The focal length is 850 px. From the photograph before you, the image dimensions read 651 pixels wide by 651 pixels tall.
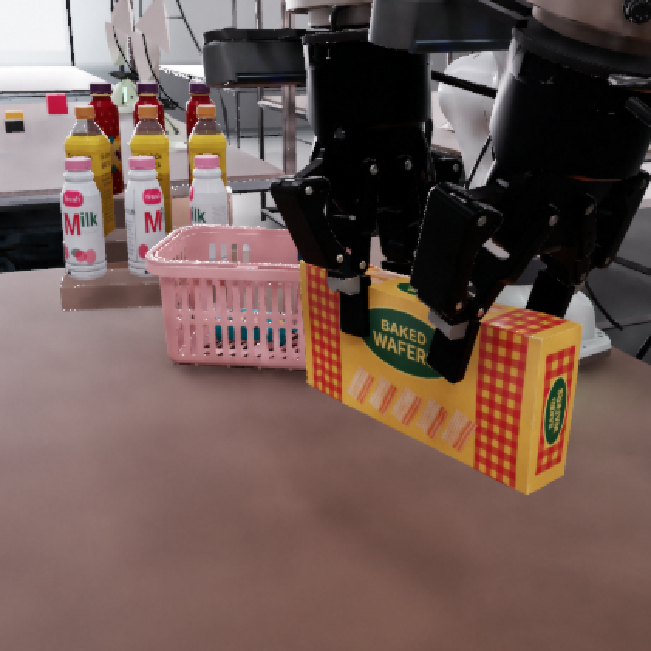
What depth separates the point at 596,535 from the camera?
0.776 metres

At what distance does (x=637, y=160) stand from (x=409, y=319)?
0.166 meters

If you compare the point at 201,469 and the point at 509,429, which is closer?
the point at 509,429

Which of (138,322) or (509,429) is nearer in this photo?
(509,429)

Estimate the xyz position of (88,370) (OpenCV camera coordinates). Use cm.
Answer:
(-31.1, 5.8, 113.8)

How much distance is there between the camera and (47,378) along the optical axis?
3.660ft

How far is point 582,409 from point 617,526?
25.0 centimetres

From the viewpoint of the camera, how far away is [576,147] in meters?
0.356

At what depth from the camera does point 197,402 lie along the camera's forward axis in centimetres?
104.4

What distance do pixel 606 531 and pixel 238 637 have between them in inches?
13.81

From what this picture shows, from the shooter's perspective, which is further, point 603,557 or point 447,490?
point 447,490

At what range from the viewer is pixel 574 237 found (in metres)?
0.422

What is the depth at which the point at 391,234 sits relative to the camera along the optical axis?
0.530 metres

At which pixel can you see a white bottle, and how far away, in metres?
(88,220), 1.331 metres

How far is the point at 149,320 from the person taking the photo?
1.316 meters

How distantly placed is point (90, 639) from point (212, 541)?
0.471ft

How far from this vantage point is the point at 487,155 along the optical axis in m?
1.059

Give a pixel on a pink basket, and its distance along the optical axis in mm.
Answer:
(274, 268), 1054 mm

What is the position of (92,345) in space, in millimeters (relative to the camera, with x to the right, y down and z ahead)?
(-330, 27, 1221)
